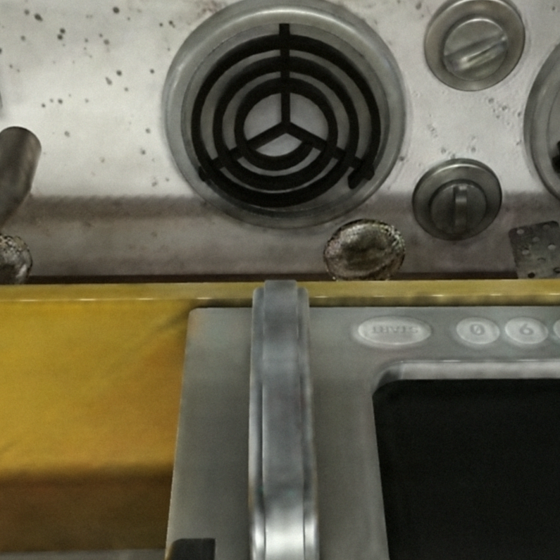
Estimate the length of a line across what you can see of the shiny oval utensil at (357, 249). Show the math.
Actual size: about 4.4 cm
Endpoints: (324, 250), (405, 249)
Size in pixels = sqrt((405 - 324)^2 + (250 - 249)^2) = 81 px
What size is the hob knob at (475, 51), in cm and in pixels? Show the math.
Actual size: about 3.4 cm
Endpoints: (475, 13), (475, 81)
Size in pixels = 81 - 13 = 68 px
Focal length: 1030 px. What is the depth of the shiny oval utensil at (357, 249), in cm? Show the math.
Depth = focal length * actual size / size in pixels = 1030 * 4.4 / 81 = 56.0 cm
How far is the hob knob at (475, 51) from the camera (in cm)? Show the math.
Depth = focal length * actual size / size in pixels = 1030 * 3.4 / 68 = 51.5 cm
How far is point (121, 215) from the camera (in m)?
0.610
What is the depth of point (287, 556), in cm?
24.8
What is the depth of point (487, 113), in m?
0.576
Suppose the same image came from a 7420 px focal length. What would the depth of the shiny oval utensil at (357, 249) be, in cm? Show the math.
Depth = focal length * actual size / size in pixels = 7420 * 4.4 / 81 = 403.1 cm
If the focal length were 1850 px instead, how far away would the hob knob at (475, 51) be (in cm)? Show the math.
Depth = focal length * actual size / size in pixels = 1850 * 3.4 / 68 = 92.5 cm
